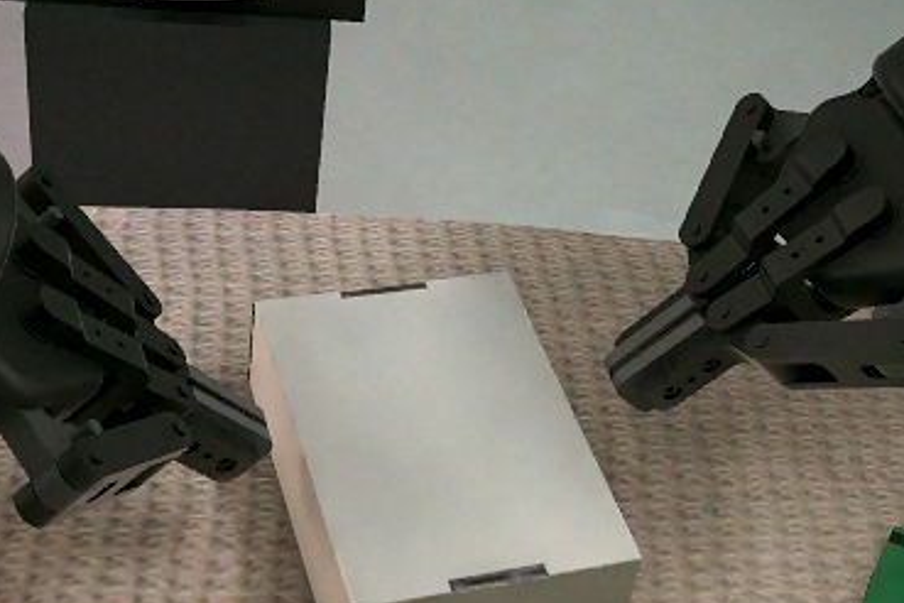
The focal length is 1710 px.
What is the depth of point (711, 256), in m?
0.563
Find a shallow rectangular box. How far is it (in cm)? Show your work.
Pixel: (398, 403)
Endpoints: (289, 513), (580, 426)
Size in pixels = sqrt((580 - 289)^2 + (513 - 426)^2) = 304 px
Physical size ≈ 9.8 cm
Distance from the camera = focal length * physical size / size in pixels = 1710 * 9.8 / 304 = 55.1 cm
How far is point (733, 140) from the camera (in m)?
0.581
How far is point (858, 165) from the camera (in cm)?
54.4
